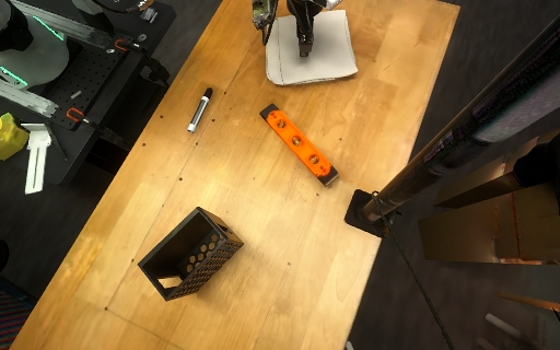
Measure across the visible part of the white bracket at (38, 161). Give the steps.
True span ≈ 17.1 cm
Edges: (36, 123), (40, 191)
Apparent span = √((40 - 36)² + (191 - 123)²) = 68 px
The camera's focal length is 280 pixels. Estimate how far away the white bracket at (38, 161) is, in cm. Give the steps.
Distance from the camera = focal length × true span / apparent span = 280 × 17.1 / 68 = 70.4 cm
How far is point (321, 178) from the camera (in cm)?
59.9
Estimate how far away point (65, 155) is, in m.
0.699
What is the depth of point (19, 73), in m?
0.686
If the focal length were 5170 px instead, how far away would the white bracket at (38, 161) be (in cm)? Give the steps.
Distance from the camera = focal length × true span / apparent span = 5170 × 17.1 / 68 = 1300.1 cm
